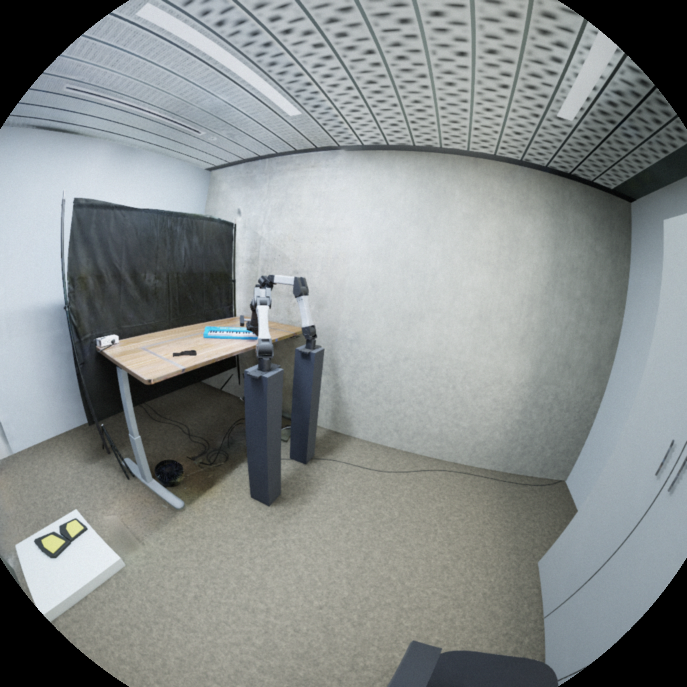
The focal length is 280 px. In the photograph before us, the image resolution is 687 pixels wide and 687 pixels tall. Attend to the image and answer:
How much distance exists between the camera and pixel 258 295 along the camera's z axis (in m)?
1.404

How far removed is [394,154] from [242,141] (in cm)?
123.7

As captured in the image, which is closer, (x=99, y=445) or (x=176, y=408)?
(x=99, y=445)

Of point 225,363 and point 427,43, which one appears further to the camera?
point 225,363

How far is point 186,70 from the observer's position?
0.761m

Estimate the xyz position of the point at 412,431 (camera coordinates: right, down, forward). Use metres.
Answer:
(0.566, 0.714, 2.152)

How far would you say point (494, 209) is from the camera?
163.7cm

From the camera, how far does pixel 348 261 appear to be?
6.917ft

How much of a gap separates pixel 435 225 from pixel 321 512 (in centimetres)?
207.5

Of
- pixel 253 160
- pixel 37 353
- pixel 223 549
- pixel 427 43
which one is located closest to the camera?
pixel 427 43

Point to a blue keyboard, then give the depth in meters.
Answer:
[220, 330], 1.781 meters

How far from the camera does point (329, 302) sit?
87.60 inches

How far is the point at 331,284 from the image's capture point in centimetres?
219.1

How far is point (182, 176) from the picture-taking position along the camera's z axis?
6.994 ft

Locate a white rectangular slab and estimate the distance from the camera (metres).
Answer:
(89, 532), 0.771 metres

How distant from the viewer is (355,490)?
1703 millimetres

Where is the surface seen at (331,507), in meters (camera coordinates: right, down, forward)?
(-0.077, 1.019, 1.528)

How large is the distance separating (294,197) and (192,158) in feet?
3.875

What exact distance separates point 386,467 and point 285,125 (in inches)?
103.80
